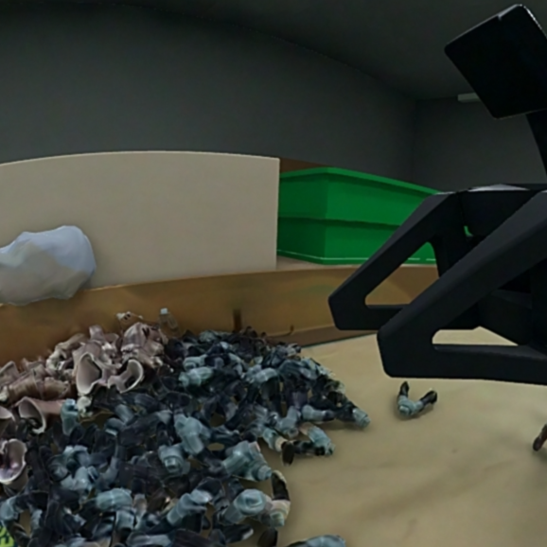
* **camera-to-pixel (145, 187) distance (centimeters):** 36.3
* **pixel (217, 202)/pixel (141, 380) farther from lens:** pixel (217, 202)
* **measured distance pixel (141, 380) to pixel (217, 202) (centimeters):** 23.1
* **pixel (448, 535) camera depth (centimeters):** 14.0
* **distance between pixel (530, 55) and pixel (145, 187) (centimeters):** 35.2
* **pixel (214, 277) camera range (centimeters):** 41.1
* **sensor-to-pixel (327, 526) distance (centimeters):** 15.5
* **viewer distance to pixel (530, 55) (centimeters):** 9.3
